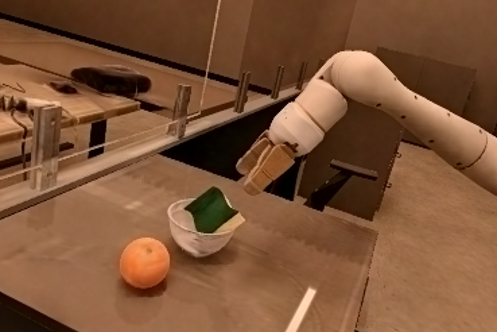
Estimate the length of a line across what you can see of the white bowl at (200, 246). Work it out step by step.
Physical size ≈ 11.5 cm
Edges: (168, 211), (222, 247)
Size in the image = √((222 - 168)² + (247 - 211)²) = 65 px
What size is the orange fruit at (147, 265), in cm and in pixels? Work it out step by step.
Physical size ≈ 7.2 cm
Edges: (128, 246), (161, 280)
Size in the image = √((161 - 128)² + (280 - 246)²) = 47 px
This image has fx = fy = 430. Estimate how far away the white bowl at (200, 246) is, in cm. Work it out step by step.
Depth = focal length · physical size / size in the image = 430 · 11.5 / 65 = 76.1 cm
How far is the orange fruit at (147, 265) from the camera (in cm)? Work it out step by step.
Depth = focal length · physical size / size in the image = 430 · 7.2 / 47 = 65.9 cm
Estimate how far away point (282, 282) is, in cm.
75.9
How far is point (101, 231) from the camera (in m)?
0.790
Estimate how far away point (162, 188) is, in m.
1.006
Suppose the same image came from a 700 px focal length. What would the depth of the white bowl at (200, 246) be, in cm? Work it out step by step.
Depth = focal length · physical size / size in the image = 700 · 11.5 / 65 = 123.8 cm
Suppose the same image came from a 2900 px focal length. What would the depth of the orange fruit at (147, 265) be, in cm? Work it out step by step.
Depth = focal length · physical size / size in the image = 2900 · 7.2 / 47 = 444.3 cm
